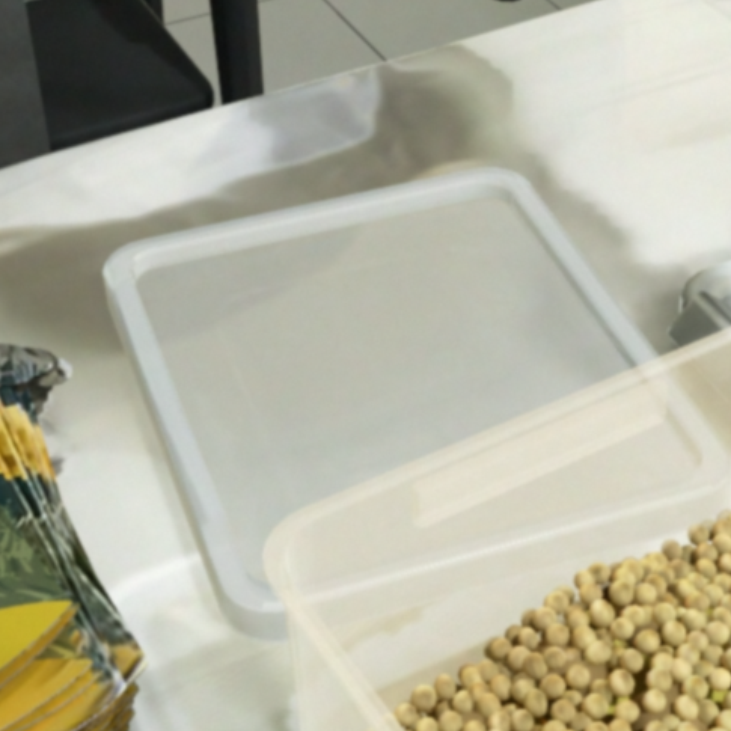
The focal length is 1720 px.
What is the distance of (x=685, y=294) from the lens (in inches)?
31.83

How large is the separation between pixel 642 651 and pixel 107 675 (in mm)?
184

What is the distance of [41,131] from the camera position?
1.09 meters

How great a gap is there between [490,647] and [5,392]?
25.6 centimetres

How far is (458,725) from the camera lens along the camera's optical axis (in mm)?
573

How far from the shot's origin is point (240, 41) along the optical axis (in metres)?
1.54

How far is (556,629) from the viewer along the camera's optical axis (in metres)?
0.58

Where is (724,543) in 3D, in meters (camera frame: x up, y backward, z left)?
(-0.064, -0.618, -0.129)

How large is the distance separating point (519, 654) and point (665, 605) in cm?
5.3

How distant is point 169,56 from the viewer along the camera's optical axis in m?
1.67

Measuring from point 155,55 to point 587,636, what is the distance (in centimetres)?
119.2

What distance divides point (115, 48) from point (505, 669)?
1.21 m

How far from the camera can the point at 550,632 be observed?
0.58m

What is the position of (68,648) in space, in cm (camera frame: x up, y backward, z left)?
(-9.9, -60.5, 10.3)

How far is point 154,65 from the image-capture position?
1.66 metres

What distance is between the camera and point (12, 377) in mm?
739

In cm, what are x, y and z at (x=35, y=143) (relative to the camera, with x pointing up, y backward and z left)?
(14.0, -108.9, 20.8)
